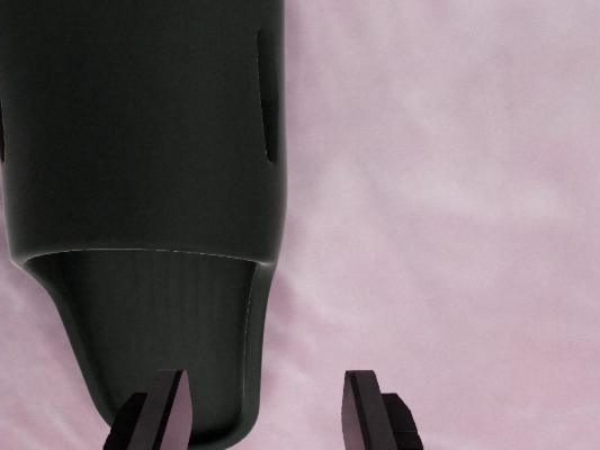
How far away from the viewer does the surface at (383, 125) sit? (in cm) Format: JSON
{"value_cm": 17.4}
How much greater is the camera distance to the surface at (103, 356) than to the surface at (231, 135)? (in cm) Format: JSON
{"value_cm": 8.1}
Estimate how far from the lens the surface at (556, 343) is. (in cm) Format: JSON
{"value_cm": 21.9}
